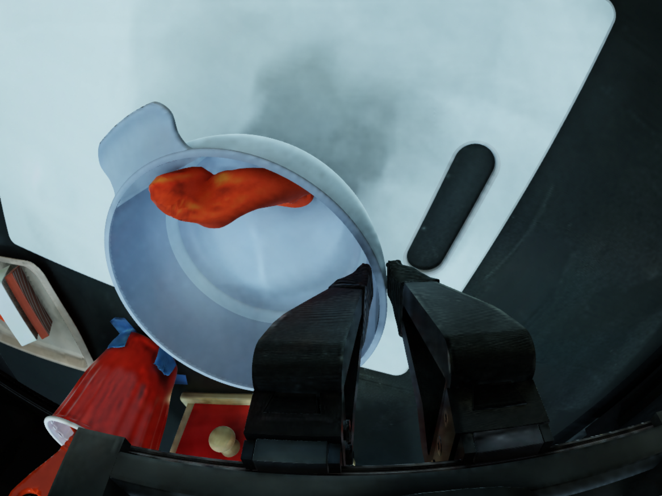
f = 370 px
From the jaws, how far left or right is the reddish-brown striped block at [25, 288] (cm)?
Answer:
Left 31.8 cm.
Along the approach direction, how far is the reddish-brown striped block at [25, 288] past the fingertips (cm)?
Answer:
Around 6.3 cm.
